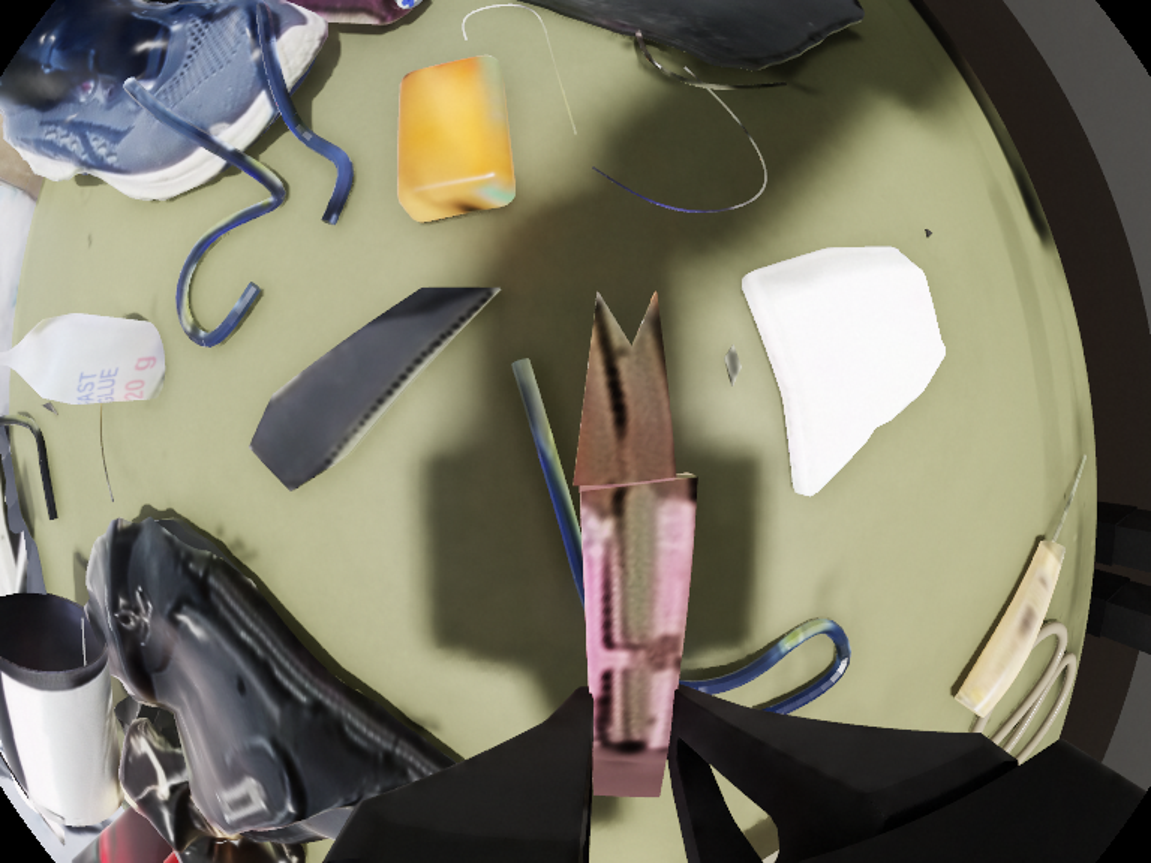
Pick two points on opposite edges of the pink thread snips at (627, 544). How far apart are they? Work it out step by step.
Physical size: about 2.1 cm
Edge pixels: (581, 544), (693, 544)
Apparent size = 693 - 581 = 112 px
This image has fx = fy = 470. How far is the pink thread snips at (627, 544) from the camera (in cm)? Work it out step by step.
Depth = focal length * physical size / apparent size = 470 * 2.1 / 112 = 8.8 cm
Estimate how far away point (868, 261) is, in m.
0.14
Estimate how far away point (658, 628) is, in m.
0.09
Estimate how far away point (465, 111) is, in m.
0.13
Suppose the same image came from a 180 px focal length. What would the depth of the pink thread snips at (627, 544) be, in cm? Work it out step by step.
Depth = focal length * physical size / apparent size = 180 * 2.1 / 112 = 3.4 cm
